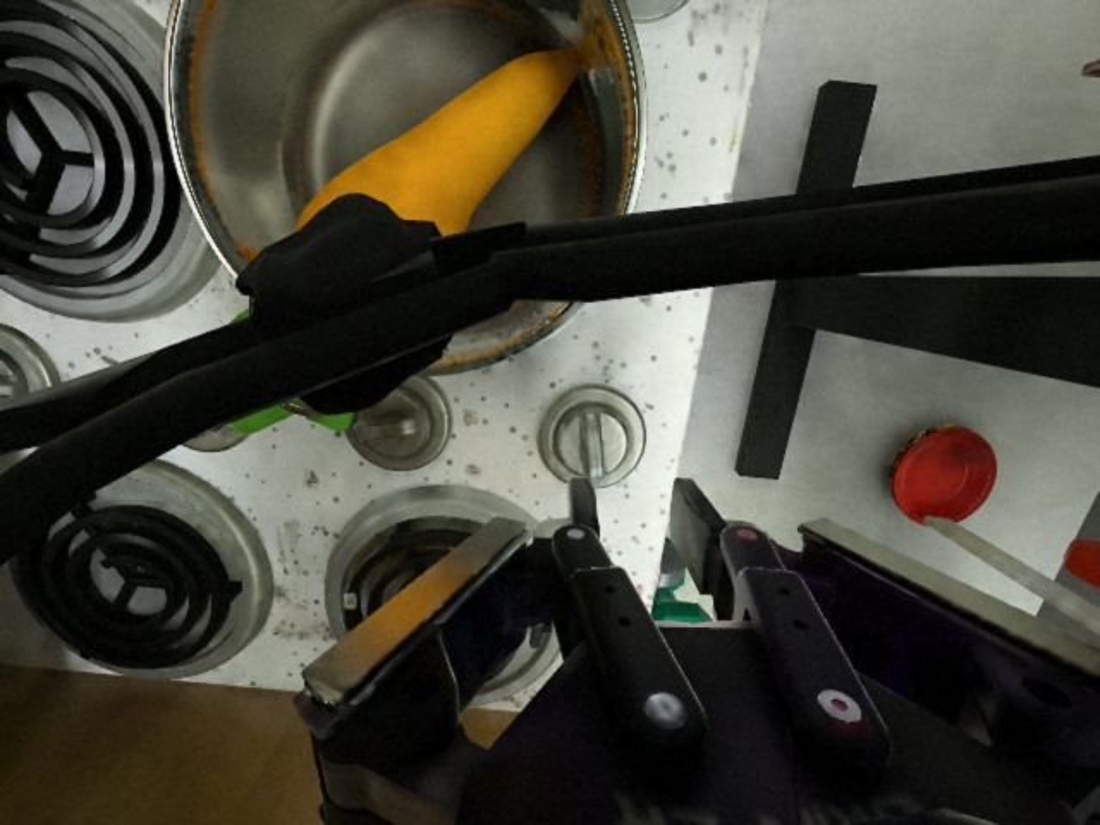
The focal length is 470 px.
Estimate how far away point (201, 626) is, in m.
0.262
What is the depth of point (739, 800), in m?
0.061
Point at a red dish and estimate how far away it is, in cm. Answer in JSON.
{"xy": [941, 466], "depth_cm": 81.8}
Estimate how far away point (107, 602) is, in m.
0.254
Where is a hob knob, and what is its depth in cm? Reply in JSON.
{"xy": [586, 437], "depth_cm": 21.3}
